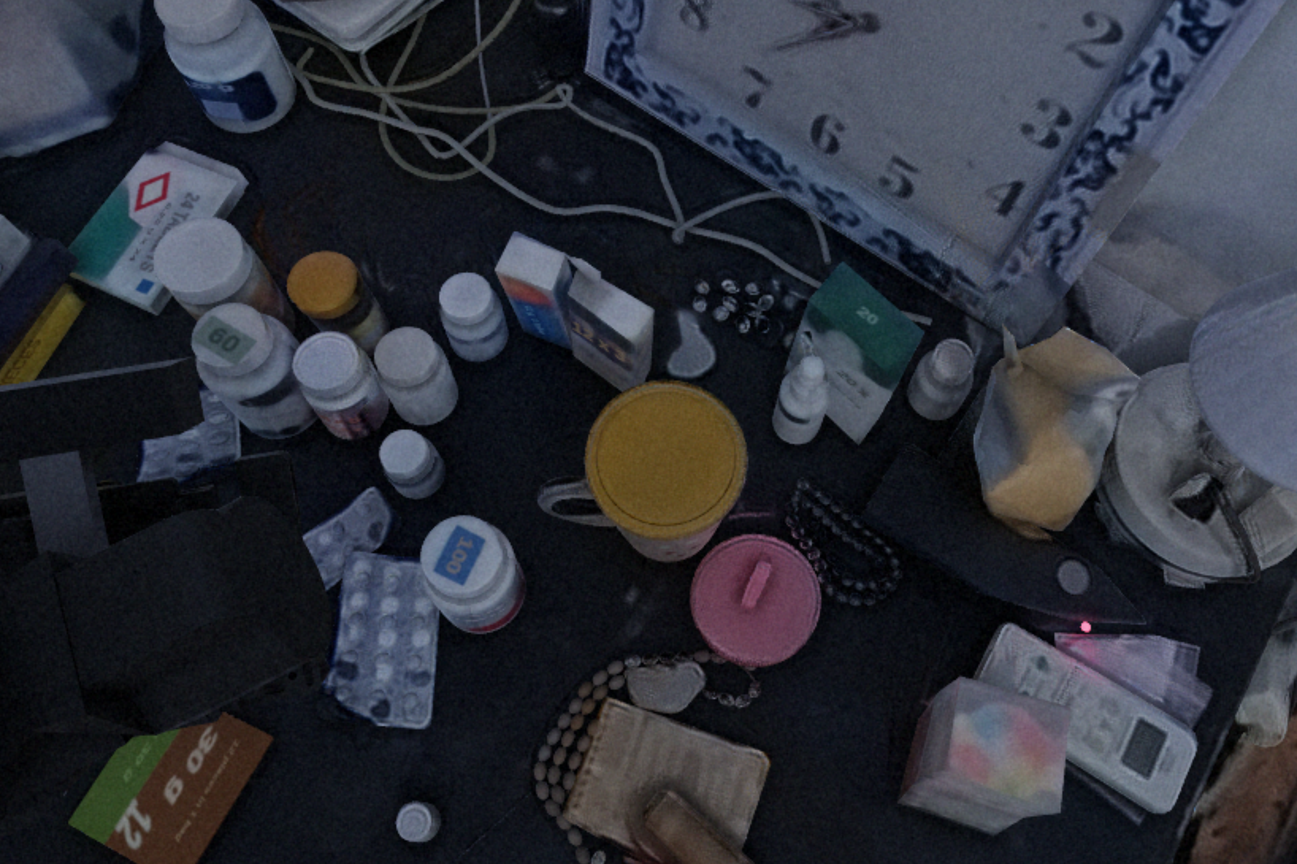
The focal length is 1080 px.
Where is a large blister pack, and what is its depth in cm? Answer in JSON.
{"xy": [401, 655], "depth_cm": 61.9}
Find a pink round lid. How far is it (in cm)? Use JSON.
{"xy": [753, 585], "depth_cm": 61.8}
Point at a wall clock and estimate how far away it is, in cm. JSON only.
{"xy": [761, 11], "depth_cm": 69.7}
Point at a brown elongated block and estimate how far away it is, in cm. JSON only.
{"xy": [725, 856], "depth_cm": 56.6}
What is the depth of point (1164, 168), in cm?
66.0
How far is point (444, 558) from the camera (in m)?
0.557
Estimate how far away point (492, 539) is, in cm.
56.3
